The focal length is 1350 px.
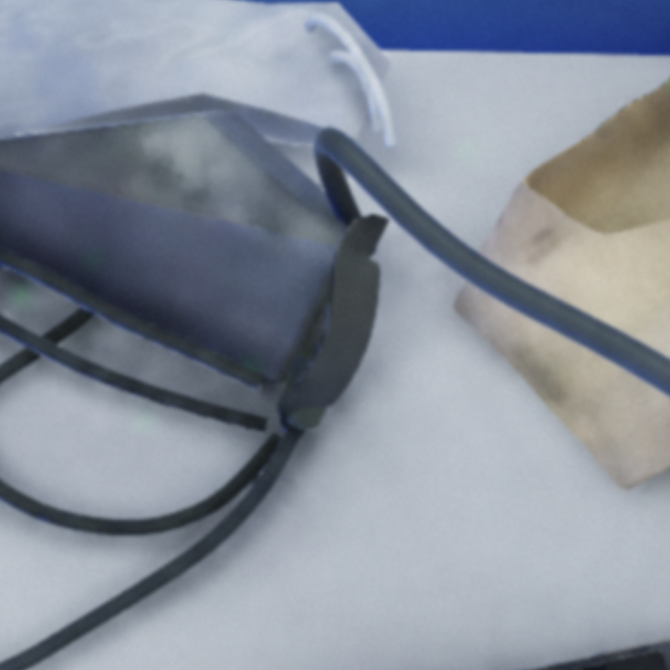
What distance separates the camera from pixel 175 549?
360mm

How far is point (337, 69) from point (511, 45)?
10.6cm

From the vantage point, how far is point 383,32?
1.539 feet

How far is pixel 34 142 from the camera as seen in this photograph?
379mm

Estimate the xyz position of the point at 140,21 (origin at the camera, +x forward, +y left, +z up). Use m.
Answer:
(0.406, 0.058, 0.093)

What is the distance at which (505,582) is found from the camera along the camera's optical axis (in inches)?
14.35

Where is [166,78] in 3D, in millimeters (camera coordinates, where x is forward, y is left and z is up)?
(399, 49, 75)

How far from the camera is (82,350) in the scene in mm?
393

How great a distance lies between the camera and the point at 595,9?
0.468 meters

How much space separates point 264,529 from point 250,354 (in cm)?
4.8

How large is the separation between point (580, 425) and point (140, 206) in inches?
5.52

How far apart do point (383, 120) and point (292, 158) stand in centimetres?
6.4

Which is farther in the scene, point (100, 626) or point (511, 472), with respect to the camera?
point (511, 472)

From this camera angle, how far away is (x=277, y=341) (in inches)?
14.37

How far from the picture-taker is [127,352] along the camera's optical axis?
0.394 m
